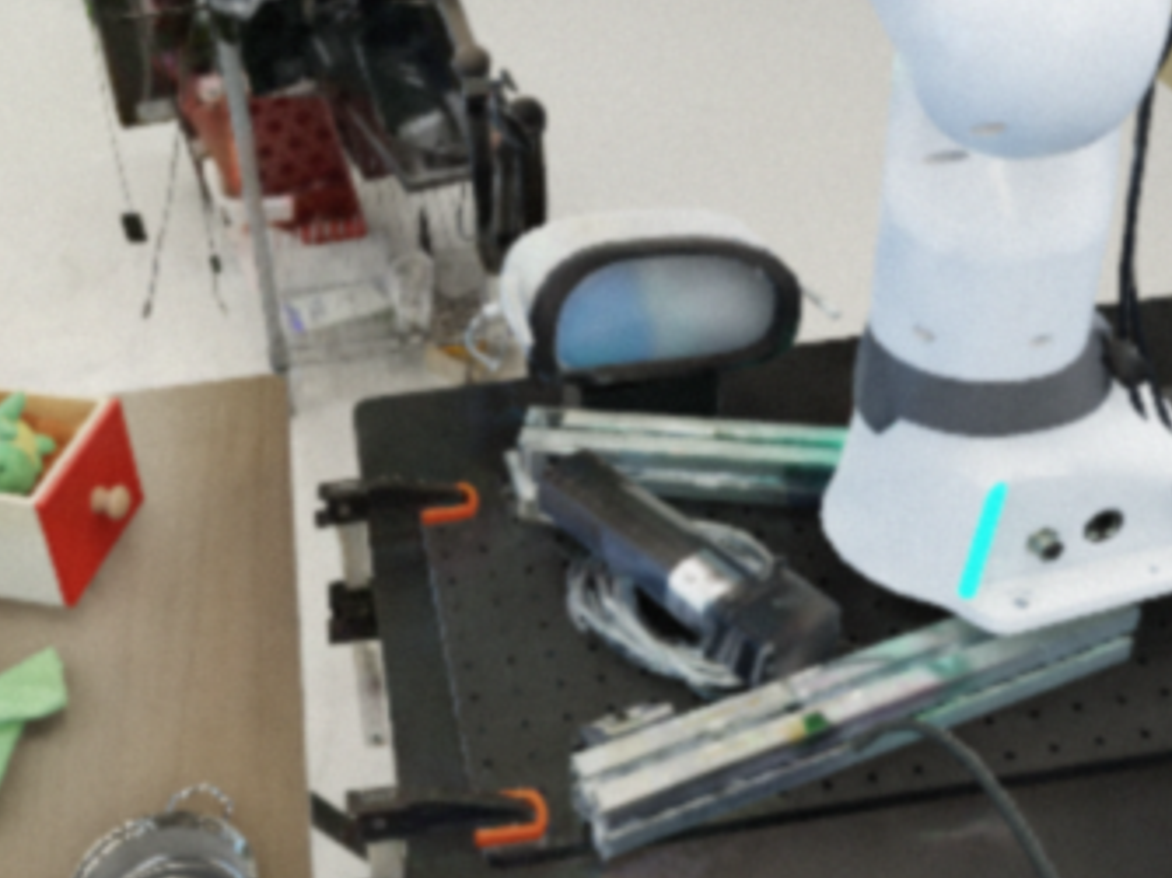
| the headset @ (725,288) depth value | 39.7 inches. |
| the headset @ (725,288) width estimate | 4.5 inches. |
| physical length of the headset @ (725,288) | 8.3 inches. |
